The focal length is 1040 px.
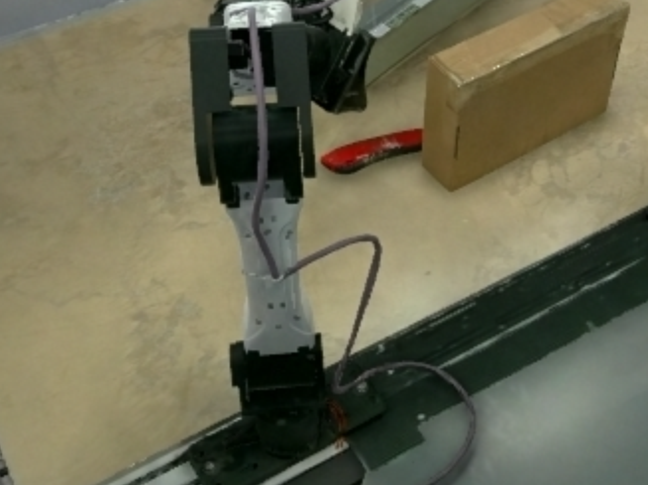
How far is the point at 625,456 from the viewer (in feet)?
3.472

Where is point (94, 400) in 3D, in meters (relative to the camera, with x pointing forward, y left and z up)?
(1.131, 0.240, -0.165)

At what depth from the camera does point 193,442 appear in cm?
109.4

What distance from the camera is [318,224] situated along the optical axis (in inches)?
50.08

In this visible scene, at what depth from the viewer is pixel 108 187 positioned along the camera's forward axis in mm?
1323

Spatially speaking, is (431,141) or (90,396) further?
(431,141)

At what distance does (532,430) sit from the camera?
3.547ft

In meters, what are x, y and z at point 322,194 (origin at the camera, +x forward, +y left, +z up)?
(1.302, 0.002, 0.060)

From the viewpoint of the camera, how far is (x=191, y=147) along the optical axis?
1.362 meters

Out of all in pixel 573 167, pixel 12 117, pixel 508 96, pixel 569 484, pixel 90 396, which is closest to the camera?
pixel 569 484

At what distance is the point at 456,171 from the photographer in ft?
4.155

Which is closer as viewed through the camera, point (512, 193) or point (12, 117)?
point (512, 193)

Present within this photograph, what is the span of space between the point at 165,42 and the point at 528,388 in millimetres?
737

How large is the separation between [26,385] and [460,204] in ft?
1.773

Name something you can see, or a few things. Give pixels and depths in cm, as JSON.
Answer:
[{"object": "brown cardboard box", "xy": [494, 92], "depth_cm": 119.5}, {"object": "red box cutter knife", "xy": [401, 143], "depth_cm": 133.0}]

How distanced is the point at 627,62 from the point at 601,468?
640 millimetres

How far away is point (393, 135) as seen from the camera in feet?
4.390

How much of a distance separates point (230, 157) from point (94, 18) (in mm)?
824
